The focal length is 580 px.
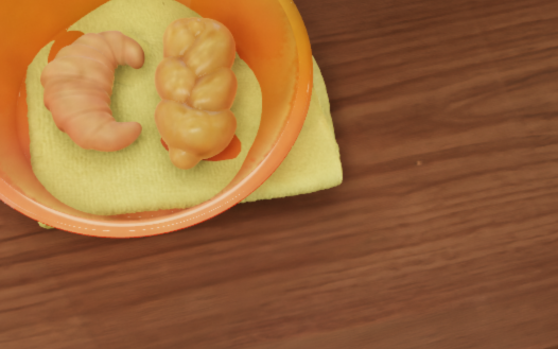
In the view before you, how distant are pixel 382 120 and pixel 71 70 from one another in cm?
16.1

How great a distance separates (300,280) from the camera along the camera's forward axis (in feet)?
0.909

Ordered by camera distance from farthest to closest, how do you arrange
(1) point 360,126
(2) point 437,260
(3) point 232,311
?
1. (1) point 360,126
2. (2) point 437,260
3. (3) point 232,311

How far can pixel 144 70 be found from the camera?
0.968 feet

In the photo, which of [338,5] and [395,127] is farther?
[338,5]

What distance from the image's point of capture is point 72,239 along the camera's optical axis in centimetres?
27.1

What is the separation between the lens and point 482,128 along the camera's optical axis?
32.1 cm

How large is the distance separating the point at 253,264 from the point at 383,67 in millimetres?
135

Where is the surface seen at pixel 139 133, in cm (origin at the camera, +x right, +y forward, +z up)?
(-6.7, 27.4, 2.0)

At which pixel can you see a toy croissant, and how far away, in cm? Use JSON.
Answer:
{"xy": [92, 60], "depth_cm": 26.9}

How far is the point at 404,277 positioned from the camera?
28.4 centimetres

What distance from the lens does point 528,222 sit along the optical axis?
30.3cm

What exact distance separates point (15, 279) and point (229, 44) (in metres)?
0.151

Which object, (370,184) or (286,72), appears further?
(370,184)

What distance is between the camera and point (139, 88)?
29.1cm

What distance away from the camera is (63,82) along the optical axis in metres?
0.262

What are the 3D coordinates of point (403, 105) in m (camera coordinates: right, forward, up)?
(0.067, 0.321, 0.037)

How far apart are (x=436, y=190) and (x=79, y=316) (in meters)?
0.187

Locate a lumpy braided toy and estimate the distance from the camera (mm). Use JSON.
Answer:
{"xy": [188, 59], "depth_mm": 274}
